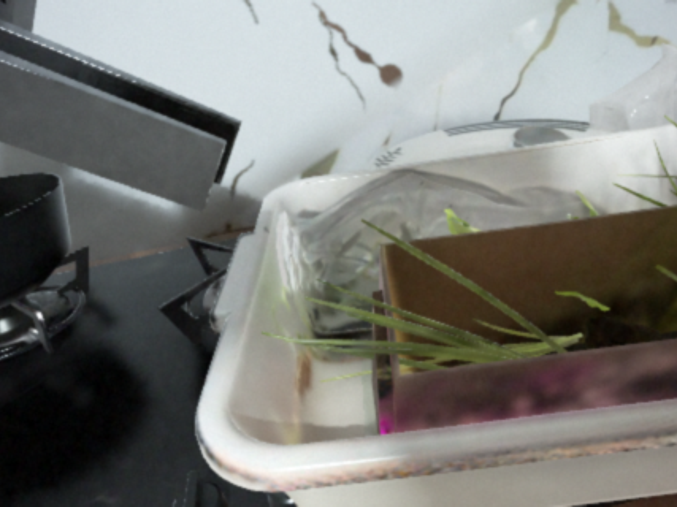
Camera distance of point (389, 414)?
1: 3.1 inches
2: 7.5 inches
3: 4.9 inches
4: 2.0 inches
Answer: 2
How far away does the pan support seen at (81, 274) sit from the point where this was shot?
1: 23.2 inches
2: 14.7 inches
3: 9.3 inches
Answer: 1
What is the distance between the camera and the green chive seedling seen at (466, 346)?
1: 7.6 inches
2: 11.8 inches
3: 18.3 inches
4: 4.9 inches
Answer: 1
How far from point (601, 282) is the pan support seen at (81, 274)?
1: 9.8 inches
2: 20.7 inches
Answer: 2
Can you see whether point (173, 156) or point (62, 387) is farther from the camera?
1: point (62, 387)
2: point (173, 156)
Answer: 1
